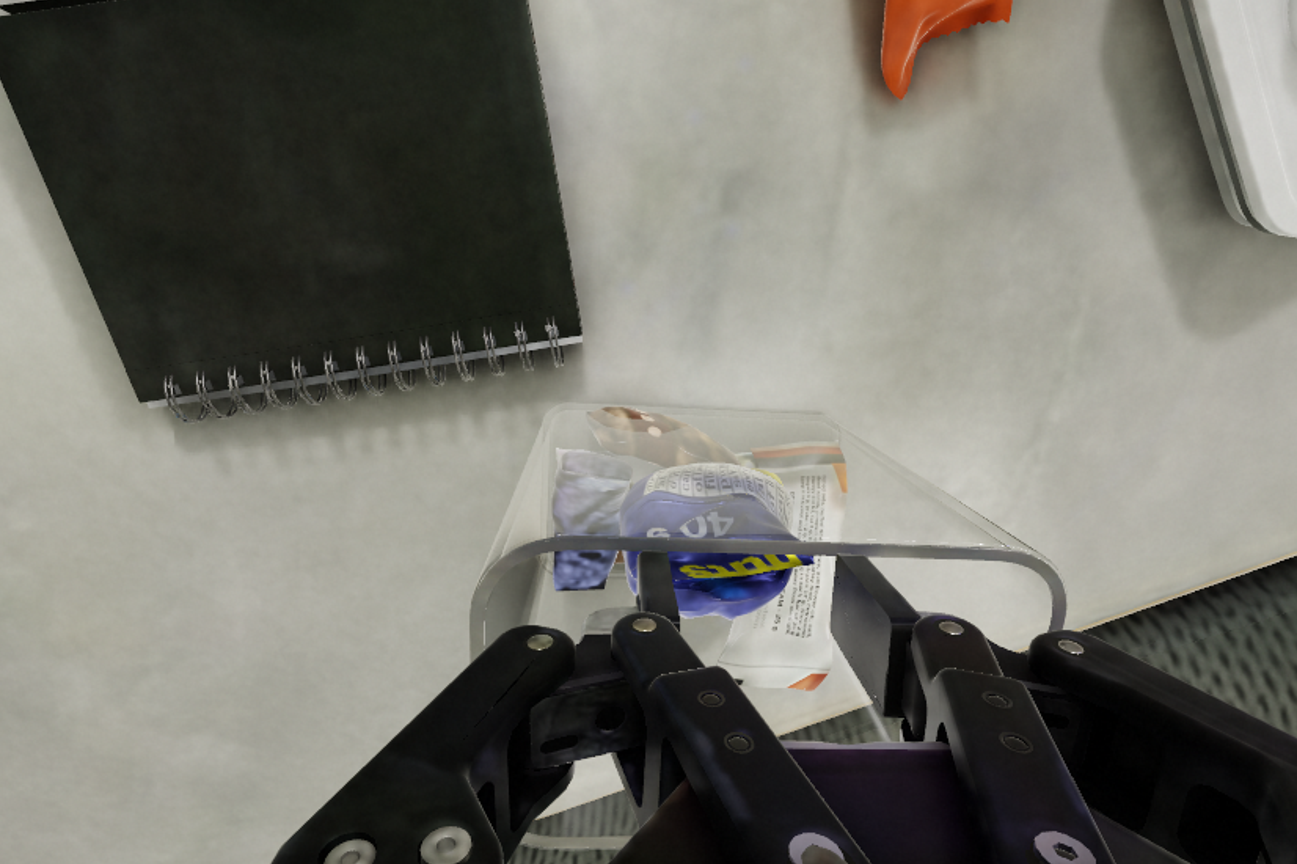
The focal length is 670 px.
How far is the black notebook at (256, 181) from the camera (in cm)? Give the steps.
Real span ≈ 18.0 cm
Opposite edges: (58, 214), (549, 133)
Apparent span = √((549 − 58)² + (214 − 133)²) = 498 px
Depth = focal length × real span ÷ apparent span = 670 × 18.0 ÷ 498 = 24.2 cm
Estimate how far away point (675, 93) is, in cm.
26.3
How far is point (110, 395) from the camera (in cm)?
28.6
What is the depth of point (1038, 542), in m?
0.352
